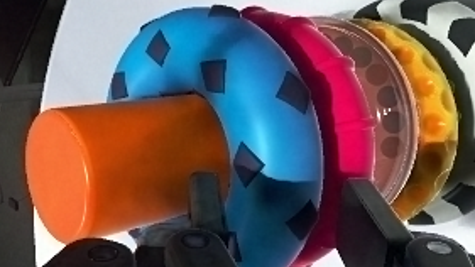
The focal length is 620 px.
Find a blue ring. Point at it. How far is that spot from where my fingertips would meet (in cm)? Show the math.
Where the fingertips would meet: at (275, 203), depth ≈ 17.2 cm
Blue ring: at (278, 134), depth ≈ 17.0 cm
Forward = object depth - fingertip depth = 17.0 - 17.2 = -0.2 cm
Right of the fingertips ≈ 0.0 cm
Down from the fingertips ≈ -1.9 cm
Straight-line distance = √(forward² + right² + down²) = √((-0.2)² + 0.0² + (-1.9)²) = 1.9 cm
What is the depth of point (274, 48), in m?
0.180
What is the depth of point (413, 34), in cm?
26.6
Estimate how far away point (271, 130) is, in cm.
17.0
